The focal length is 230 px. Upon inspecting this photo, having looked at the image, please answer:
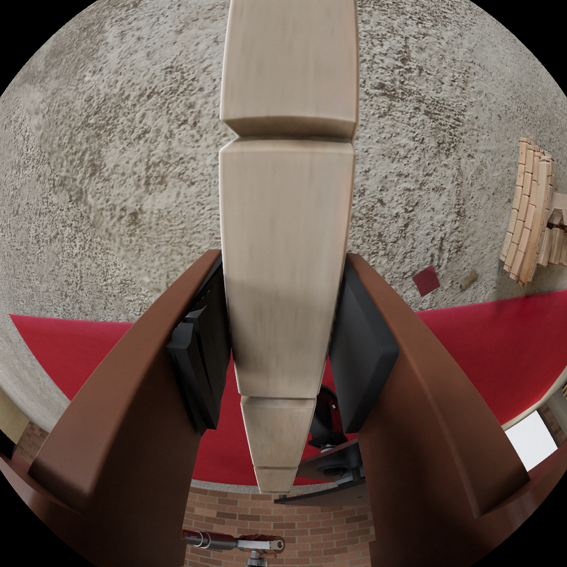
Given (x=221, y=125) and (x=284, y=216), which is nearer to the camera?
(x=284, y=216)

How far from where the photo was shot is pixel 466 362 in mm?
728

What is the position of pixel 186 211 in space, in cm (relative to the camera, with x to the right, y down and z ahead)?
(-21.0, -15.6, 46.2)

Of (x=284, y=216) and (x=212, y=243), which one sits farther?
(x=212, y=243)

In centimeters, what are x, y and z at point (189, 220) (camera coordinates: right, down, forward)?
(-20.6, -13.8, 47.2)

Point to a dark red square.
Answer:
[427, 279]

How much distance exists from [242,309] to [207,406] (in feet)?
0.073

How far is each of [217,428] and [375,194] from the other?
1.088 metres

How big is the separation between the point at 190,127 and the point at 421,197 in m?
0.522

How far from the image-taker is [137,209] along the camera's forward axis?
452 millimetres

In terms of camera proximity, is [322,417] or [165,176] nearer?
[165,176]

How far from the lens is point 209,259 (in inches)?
2.09

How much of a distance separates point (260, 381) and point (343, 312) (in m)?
0.032

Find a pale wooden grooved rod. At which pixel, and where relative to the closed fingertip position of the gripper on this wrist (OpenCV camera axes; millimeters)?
(273, 212), offset (-1, -17, -25)

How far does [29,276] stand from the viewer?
52.6 cm

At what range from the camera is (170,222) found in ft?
1.550

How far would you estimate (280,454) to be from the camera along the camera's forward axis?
90 millimetres

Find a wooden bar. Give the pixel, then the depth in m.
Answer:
(532, 239), 0.377 m

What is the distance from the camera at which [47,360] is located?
76.5cm

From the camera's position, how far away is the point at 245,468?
122.5 cm
